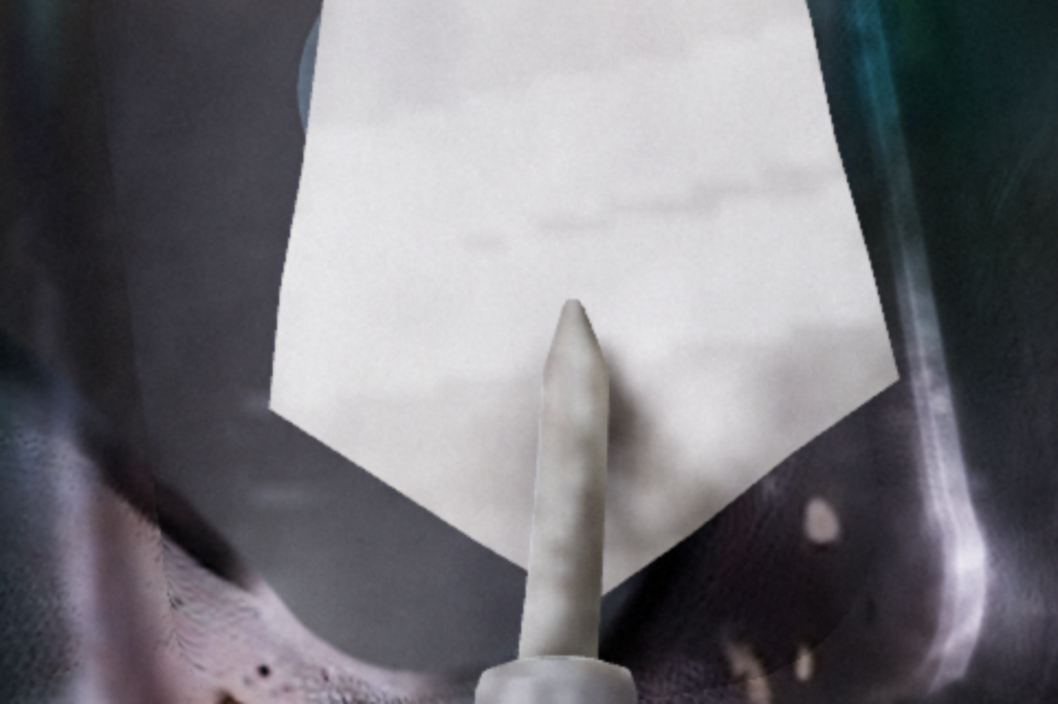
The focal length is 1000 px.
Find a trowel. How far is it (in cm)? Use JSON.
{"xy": [561, 157], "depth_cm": 16.2}
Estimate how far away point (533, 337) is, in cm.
16.3
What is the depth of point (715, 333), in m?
0.161
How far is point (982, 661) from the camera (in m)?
0.262
